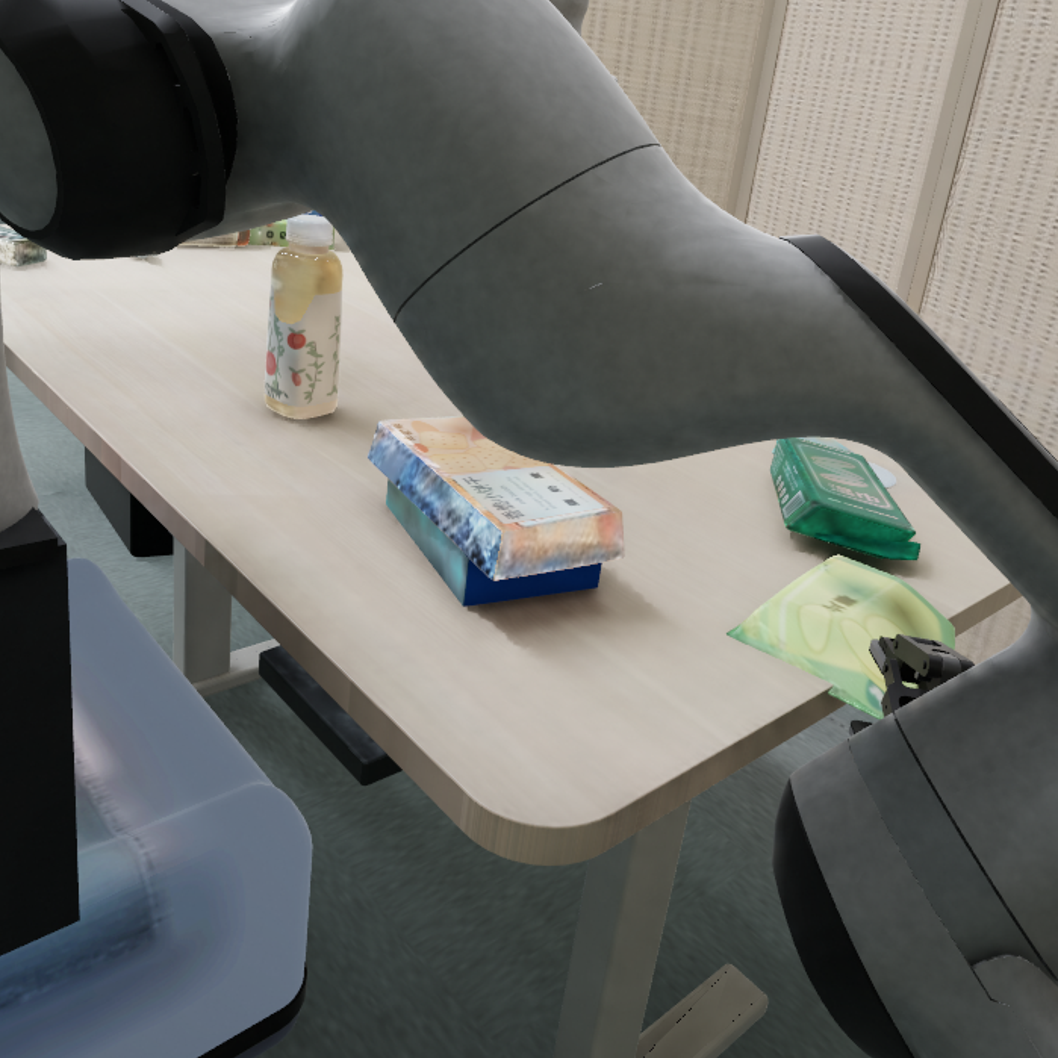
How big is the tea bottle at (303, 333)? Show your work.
Actual span ≈ 16.0 cm
Opposite edges: (300, 419), (307, 245)
Apparent span = √((307 − 300)² + (419 − 245)²) = 174 px
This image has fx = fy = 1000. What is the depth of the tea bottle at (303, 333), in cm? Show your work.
Distance = focal length × actual span ÷ apparent span = 1000 × 16.0 ÷ 174 = 92.0 cm
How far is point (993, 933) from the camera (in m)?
0.30
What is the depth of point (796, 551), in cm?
81.8
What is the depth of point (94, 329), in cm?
109.3
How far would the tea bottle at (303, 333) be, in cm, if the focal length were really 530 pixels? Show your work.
Distance = focal length × actual span ÷ apparent span = 530 × 16.0 ÷ 174 = 48.7 cm
